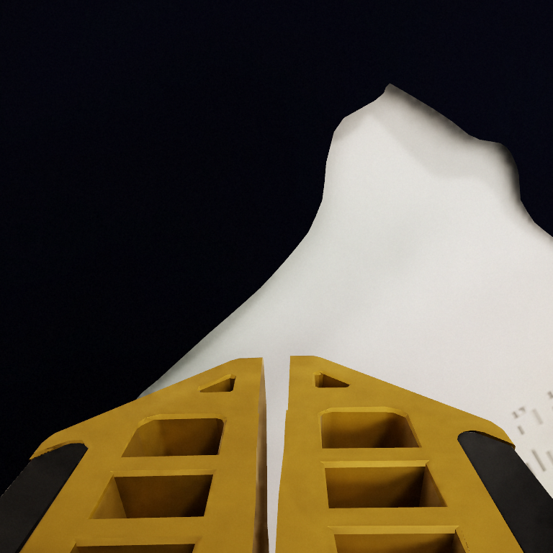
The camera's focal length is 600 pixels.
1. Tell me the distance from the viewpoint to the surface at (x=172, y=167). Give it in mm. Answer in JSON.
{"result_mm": 126}
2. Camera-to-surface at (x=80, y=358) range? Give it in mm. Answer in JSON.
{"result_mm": 138}
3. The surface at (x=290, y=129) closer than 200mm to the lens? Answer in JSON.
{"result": true}
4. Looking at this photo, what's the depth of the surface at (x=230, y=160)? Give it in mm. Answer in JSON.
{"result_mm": 125}
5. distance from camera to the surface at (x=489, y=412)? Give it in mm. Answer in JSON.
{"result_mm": 156}
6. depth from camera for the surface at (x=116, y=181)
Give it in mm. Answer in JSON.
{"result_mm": 127}
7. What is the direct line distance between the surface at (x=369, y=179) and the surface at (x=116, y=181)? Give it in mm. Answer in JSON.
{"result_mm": 55}
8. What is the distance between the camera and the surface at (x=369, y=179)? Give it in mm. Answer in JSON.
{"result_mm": 134}
